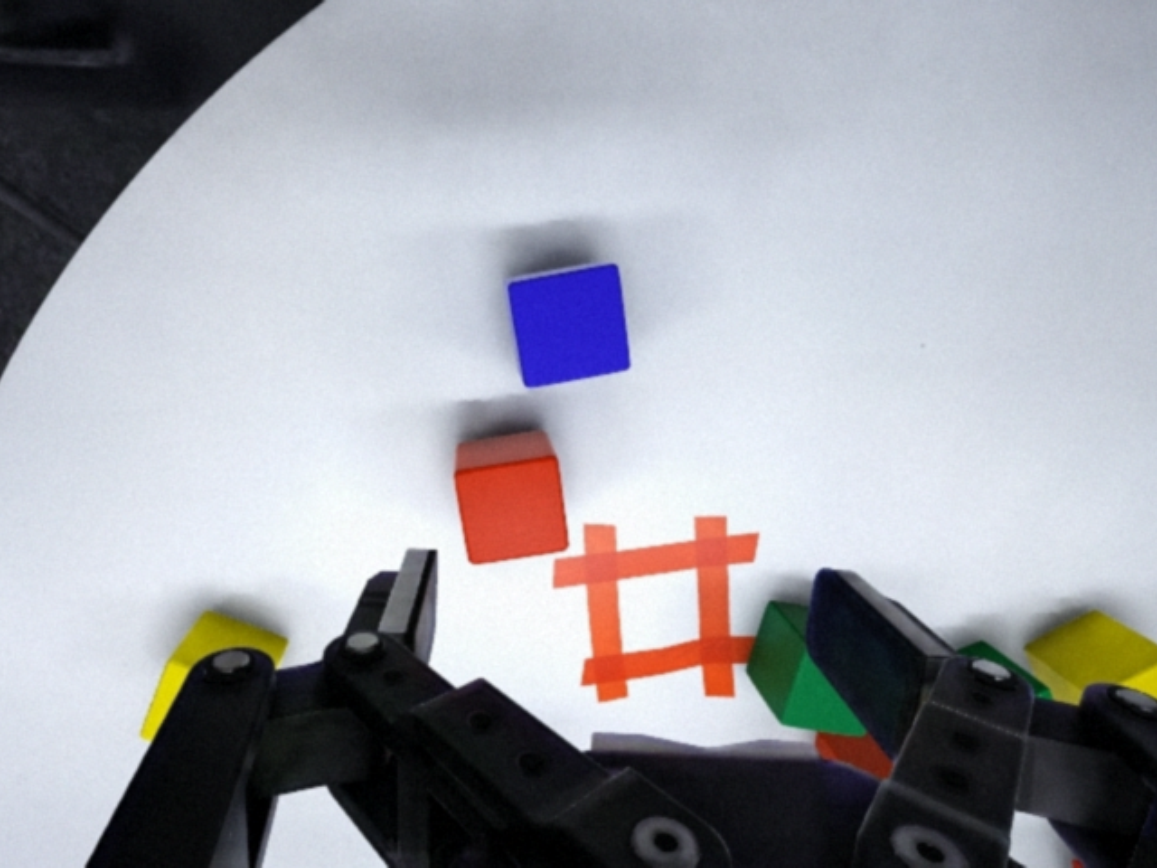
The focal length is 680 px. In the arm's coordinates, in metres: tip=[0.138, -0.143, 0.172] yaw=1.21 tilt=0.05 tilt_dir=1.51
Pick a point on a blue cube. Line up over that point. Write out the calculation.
Blue cube: pixel (577, 330)
Where the gripper would land: (536, 402)
Error right in the image ~ 0.011 m
Error up in the image ~ 0.044 m
Image right, in the arm's axes = (cos(yaw), sin(yaw)) = (cos(1.21), sin(1.21)) = (0.353, 0.936)
Image up, in the arm's axes = (-sin(yaw), cos(yaw)) = (-0.936, 0.353)
Move = error right * image right + error up * image up = 0.011 * (0.353, 0.936) + 0.044 * (-0.936, 0.353) = (-0.037, 0.026) m
New position = tip + move = (0.138, -0.143) + (-0.037, 0.026) = (0.101, -0.117) m
Length of the move = sqrt((-0.037)**2 + 0.026**2) = 0.045 m
Lined up to begin with (within 0.02 m)? 0.045 >= 0.02, so no
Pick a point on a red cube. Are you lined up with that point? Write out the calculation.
Red cube: pixel (523, 490)
Where the gripper would land: (536, 402)
Error right in the image ~ -0.009 m
Error up in the image ~ -0.033 m
Image right, in the arm's axes = (cos(yaw), sin(yaw)) = (cos(1.21), sin(1.21)) = (0.353, 0.936)
Image up, in the arm's axes = (-sin(yaw), cos(yaw)) = (-0.936, 0.353)
Move = error right * image right + error up * image up = -0.009 * (0.353, 0.936) + (-0.033) * (-0.936, 0.353) = (0.028, -0.020) m
New position = tip + move = (0.138, -0.143) + (0.028, -0.020) = (0.166, -0.163) m
Length of the move = sqrt(0.028**2 + (-0.020)**2) = 0.034 m
Lined up (within 0.02 m)? 0.034 >= 0.02, so no
